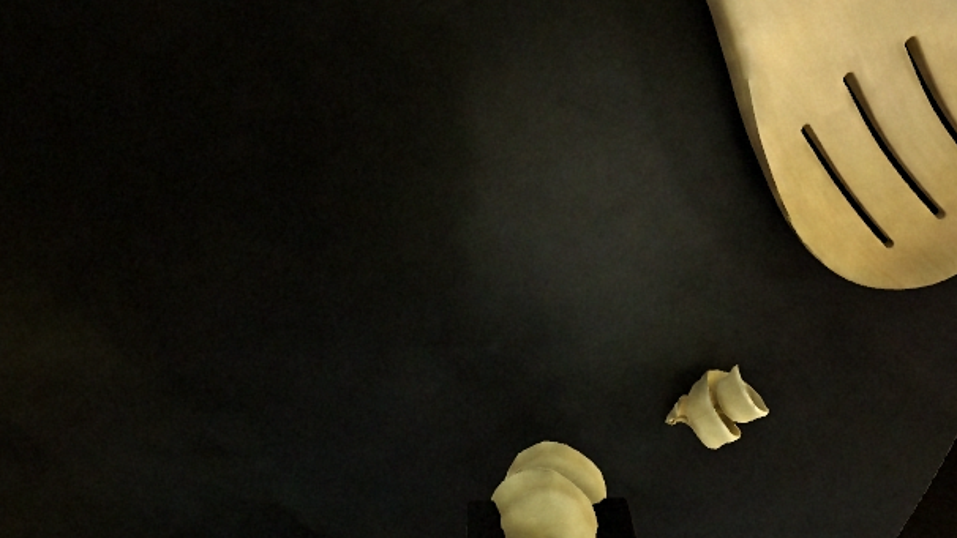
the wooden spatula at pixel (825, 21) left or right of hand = right
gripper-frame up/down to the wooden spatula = up 9.5 cm
